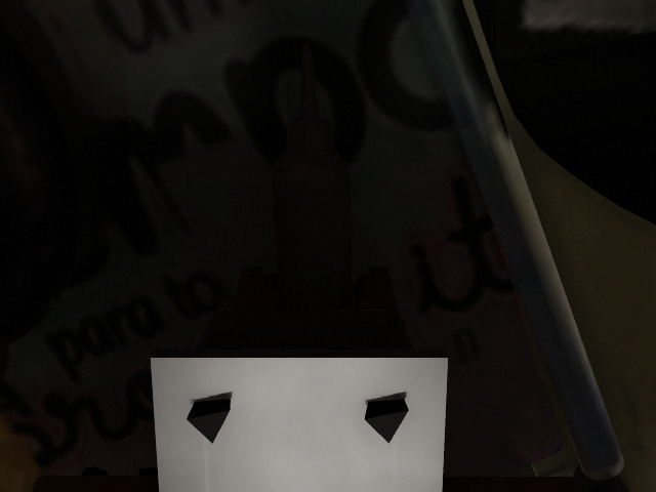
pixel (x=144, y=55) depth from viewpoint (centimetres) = 15.3
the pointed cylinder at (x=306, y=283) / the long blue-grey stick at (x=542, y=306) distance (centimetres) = 5.5
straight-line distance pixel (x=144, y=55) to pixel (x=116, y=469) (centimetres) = 10.5
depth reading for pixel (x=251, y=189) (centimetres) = 16.3
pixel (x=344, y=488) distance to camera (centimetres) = 7.1
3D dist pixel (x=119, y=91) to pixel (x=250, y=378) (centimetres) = 10.5
